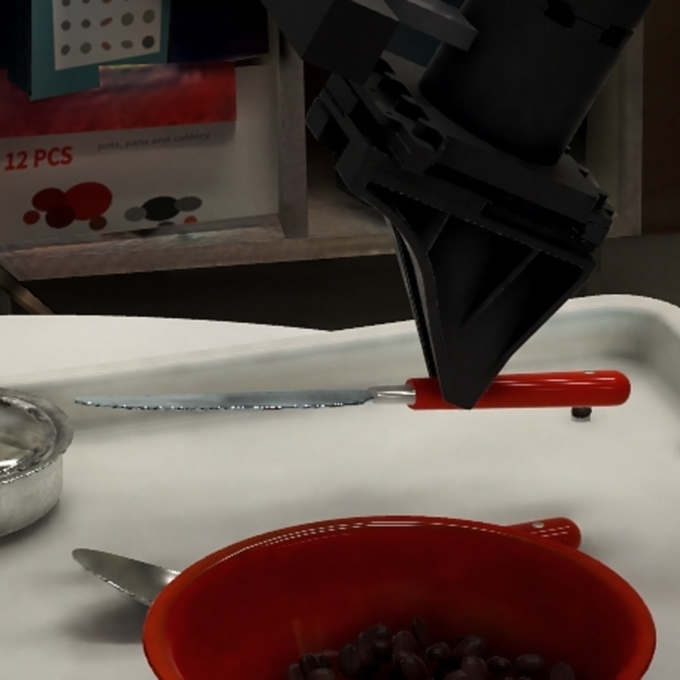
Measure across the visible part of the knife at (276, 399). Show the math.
Real size ≈ 13.0 cm
Endpoints: (95, 407), (442, 393)
Apparent size = √((442 - 95)² + (407 - 393)²) = 347 px
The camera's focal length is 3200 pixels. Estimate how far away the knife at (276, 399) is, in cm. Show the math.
Distance from the camera = focal length × real size / apparent size = 3200 × 13.0 / 347 = 119.9 cm
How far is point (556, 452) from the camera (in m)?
1.275
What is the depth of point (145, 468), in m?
1.267
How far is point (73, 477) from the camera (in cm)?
126.0
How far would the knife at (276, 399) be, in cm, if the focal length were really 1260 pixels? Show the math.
Distance from the camera = focal length × real size / apparent size = 1260 × 13.0 / 347 = 47.2 cm
